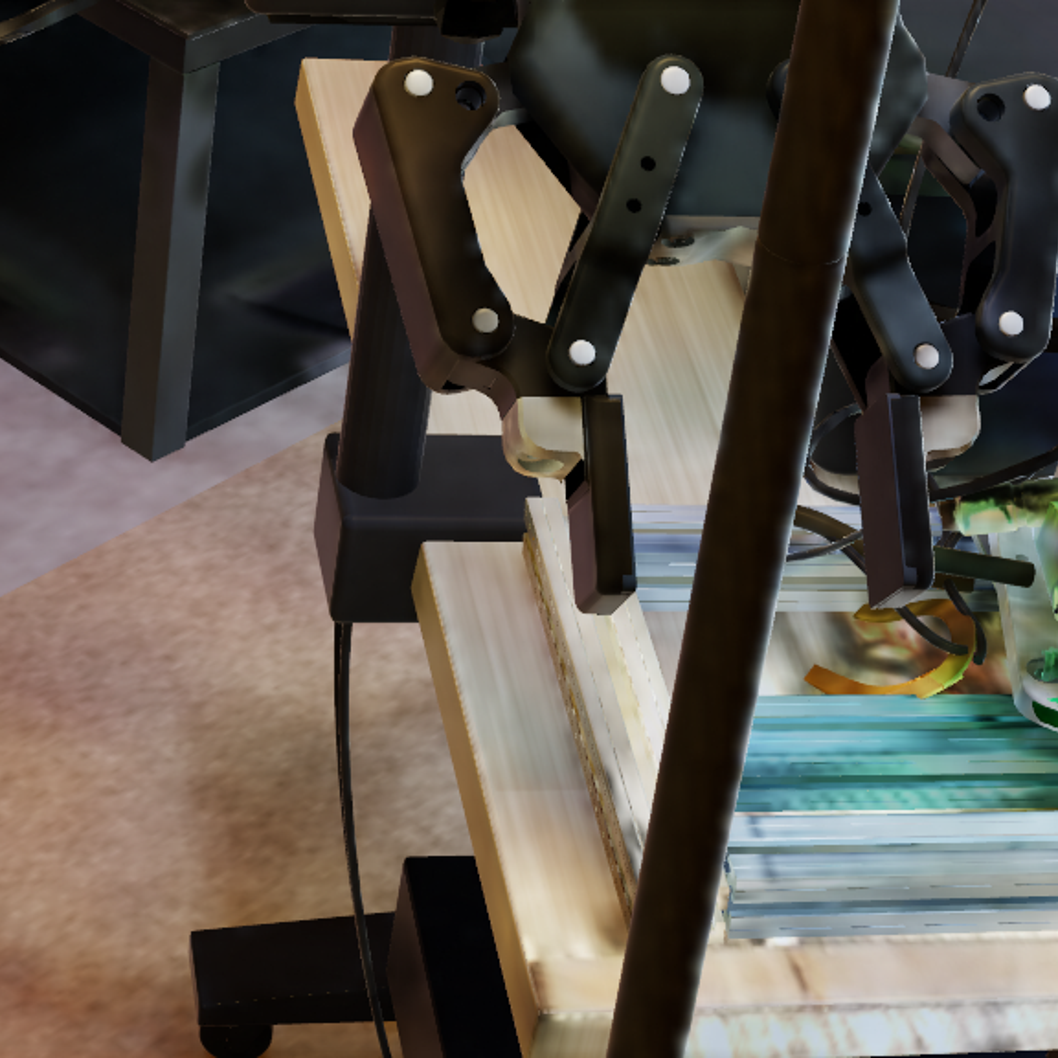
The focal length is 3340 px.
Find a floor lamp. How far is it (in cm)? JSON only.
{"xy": [652, 1018], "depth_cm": 65.9}
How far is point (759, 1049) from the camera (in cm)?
129.3
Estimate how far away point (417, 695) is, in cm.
255.4
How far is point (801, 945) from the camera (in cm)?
131.3
